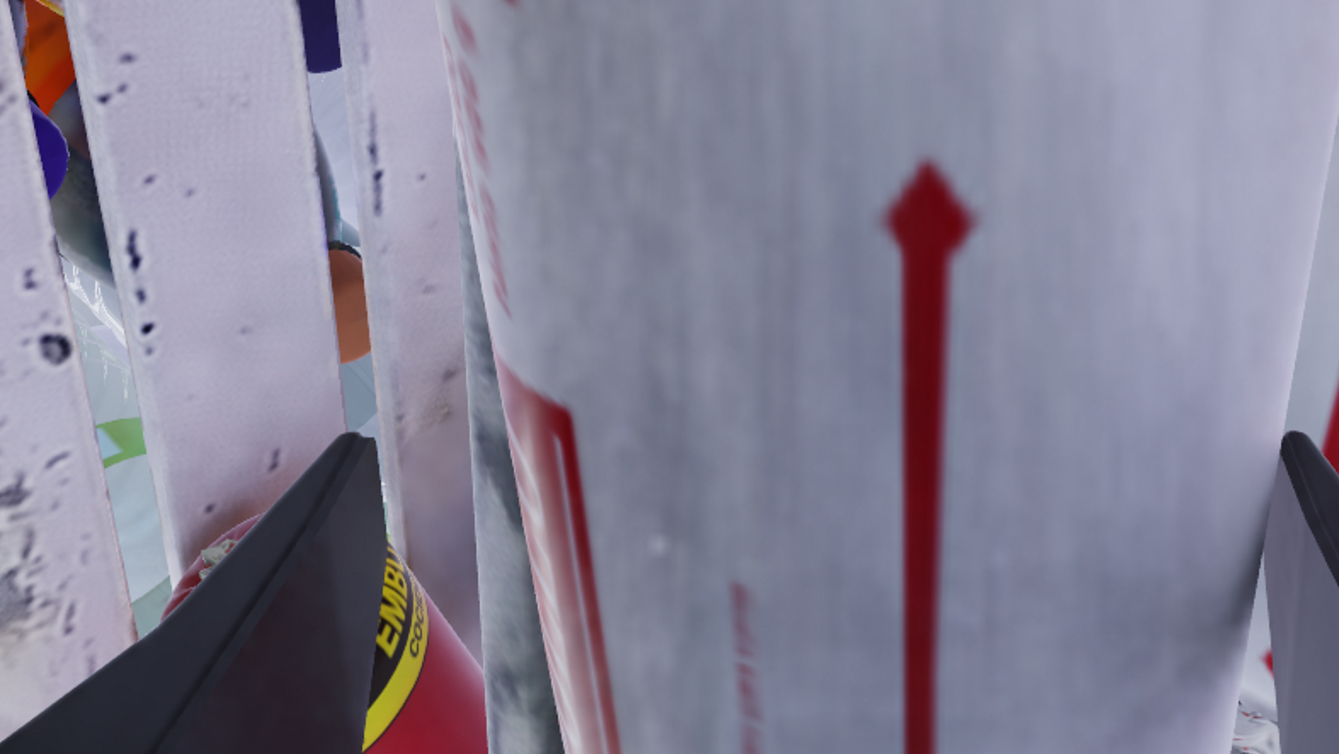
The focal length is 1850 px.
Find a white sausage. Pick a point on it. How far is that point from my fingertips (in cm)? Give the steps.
Where the fingertips would meet: at (826, 493), depth ≈ 15.6 cm
White sausage: at (820, 222), depth ≈ 10.1 cm
Ahead = object depth - fingertip depth = 10.1 - 15.6 = -5.5 cm
Right of the fingertips ≈ 0.2 cm
Down from the fingertips ≈ -2.5 cm
Total distance = √(ahead² + right² + down²) = √((-5.5)² + 0.2² + (-2.5)²) = 6.0 cm
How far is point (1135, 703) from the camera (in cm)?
13.5
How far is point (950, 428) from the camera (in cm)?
11.1
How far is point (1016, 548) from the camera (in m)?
0.119
